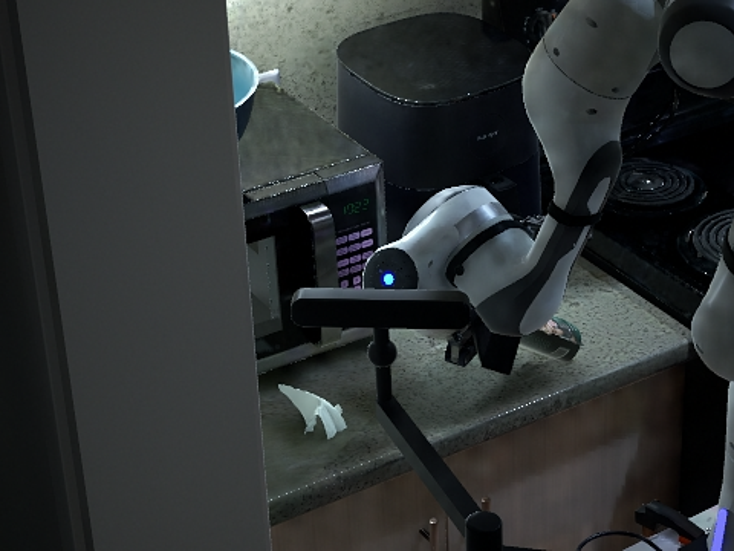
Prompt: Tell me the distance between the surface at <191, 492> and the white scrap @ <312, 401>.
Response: 0.75 m

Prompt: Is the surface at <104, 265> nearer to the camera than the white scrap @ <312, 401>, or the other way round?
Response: the surface at <104, 265>

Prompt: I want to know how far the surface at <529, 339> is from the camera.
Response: 2.40 m

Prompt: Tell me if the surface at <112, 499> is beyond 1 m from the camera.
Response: yes

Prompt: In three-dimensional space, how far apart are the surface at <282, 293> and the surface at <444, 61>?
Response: 0.46 m

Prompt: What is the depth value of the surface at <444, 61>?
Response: 2.68 m

